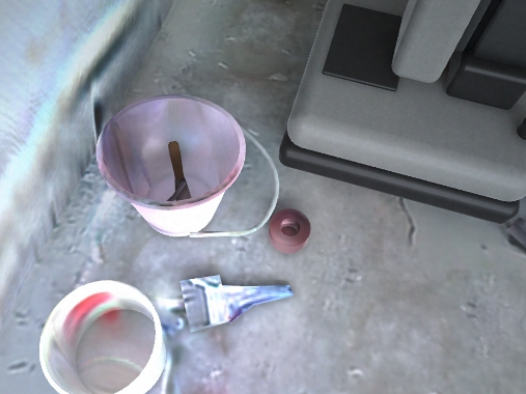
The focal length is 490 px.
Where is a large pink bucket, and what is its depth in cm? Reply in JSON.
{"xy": [211, 151], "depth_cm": 102.4}
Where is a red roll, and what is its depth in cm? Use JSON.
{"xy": [281, 228], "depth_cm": 104.3}
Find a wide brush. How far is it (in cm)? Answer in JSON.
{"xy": [218, 306], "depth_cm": 94.8}
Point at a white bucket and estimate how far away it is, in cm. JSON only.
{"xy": [78, 337], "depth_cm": 88.2}
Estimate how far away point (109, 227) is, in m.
1.04
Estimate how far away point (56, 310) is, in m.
0.78
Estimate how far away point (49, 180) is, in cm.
96.6
